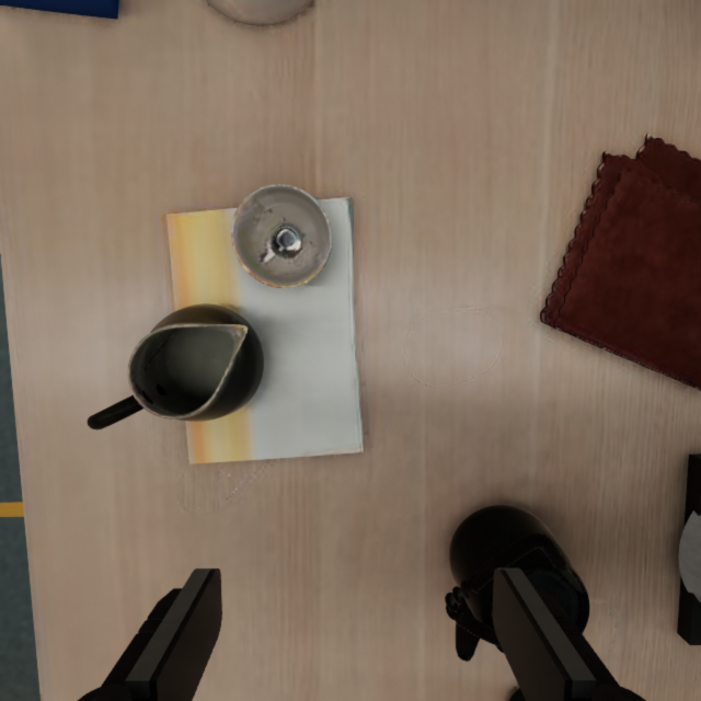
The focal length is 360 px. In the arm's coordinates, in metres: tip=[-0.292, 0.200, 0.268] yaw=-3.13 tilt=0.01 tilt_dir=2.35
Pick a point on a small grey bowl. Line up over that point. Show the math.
Small grey bowl: at (298, 248)
Going straight down, the gripper lands at: (351, 417)
Gap right in the image ~ -0.042 m
Gap up in the image ~ 0.140 m
Image right, in the arm's axes = (cos(yaw), sin(yaw)) = (cos(-3.13), sin(-3.13)) = (-1.000, -0.012)
Image up, in the arm's axes = (-sin(yaw), cos(yaw)) = (0.012, -1.000)
Move = gap right * image right + gap up * image up = -0.042 * (-1.000, -0.012) + 0.140 * (0.012, -1.000) = (0.044, -0.139) m
Goal = tip + move = (-0.292, 0.200) + (0.044, -0.139) = (-0.248, 0.061) m
Length of the move = sqrt(0.044**2 + (-0.139)**2) = 0.146 m
Lined up before moving (within 0.02 m)? 0.146 >= 0.02, so no
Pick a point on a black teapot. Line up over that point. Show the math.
Black teapot: at (502, 543)
Going straight down, the gripper lands at: (351, 417)
Gap right in the image ~ 0.113 m
Gap up in the image ~ -0.084 m
Image right, in the arm's axes = (cos(yaw), sin(yaw)) = (cos(-3.13), sin(-3.13)) = (-1.000, -0.012)
Image up, in the arm's axes = (-sin(yaw), cos(yaw)) = (0.012, -1.000)
Move = gap right * image right + gap up * image up = 0.113 * (-1.000, -0.012) + (-0.084) * (0.012, -1.000) = (-0.114, 0.083) m
Goal = tip + move = (-0.292, 0.200) + (-0.114, 0.083) = (-0.406, 0.283) m
Length of the move = sqrt((-0.114)**2 + 0.083**2) = 0.141 m
Lined up before moving (within 0.02 m)? 0.141 >= 0.02, so no
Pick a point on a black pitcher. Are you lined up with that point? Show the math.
Black pitcher: at (193, 360)
Going straight down, the gripper lands at: (351, 417)
Gap right in the image ~ -0.130 m
Gap up in the image ~ 0.050 m
Image right, in the arm's axes = (cos(yaw), sin(yaw)) = (cos(-3.13), sin(-3.13)) = (-1.000, -0.012)
Image up, in the arm's axes = (-sin(yaw), cos(yaw)) = (0.012, -1.000)
Move = gap right * image right + gap up * image up = -0.130 * (-1.000, -0.012) + 0.050 * (0.012, -1.000) = (0.131, -0.048) m
Goal = tip + move = (-0.292, 0.200) + (0.131, -0.048) = (-0.161, 0.152) m
Length of the move = sqrt(0.131**2 + (-0.048)**2) = 0.140 m
Lined up (within 0.02 m)? 0.140 >= 0.02, so no
